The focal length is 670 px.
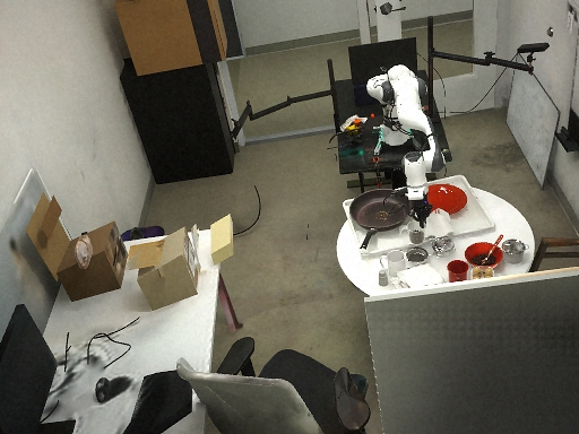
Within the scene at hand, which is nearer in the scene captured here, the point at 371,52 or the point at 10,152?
the point at 10,152

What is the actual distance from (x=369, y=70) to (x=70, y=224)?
6.289 ft

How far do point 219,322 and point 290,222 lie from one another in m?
0.966

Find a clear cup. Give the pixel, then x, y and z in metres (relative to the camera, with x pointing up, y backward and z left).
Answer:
[418, 235], at (-0.083, -2.989, -0.575)

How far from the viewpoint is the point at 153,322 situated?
3.028 meters

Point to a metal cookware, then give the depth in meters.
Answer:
(508, 246), 2.960 meters

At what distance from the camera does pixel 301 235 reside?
4489 millimetres

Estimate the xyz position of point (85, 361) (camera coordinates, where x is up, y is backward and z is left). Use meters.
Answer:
(-0.624, -2.911, 0.884)

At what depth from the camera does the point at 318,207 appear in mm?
4700

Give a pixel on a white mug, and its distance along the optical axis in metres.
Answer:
(394, 261), 3.055 metres

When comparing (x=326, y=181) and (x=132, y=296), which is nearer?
(x=132, y=296)

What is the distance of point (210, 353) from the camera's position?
2.836 metres

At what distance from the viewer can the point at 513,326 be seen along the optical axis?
1.323 metres

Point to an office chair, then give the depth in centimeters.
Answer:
[281,401], 226.3 centimeters

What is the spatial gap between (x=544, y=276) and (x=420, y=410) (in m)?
0.436

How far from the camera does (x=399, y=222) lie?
10.576 feet

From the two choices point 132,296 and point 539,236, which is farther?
point 539,236

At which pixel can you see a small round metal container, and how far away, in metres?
(414,258), 3.098 metres

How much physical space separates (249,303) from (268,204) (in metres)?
0.983

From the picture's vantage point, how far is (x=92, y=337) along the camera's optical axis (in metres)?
3.018

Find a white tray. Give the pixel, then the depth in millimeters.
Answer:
(460, 220), 3246 millimeters

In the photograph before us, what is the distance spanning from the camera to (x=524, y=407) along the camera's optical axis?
1.485 meters

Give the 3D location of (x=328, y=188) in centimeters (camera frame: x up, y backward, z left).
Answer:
(20.8, -485.9, -28.2)
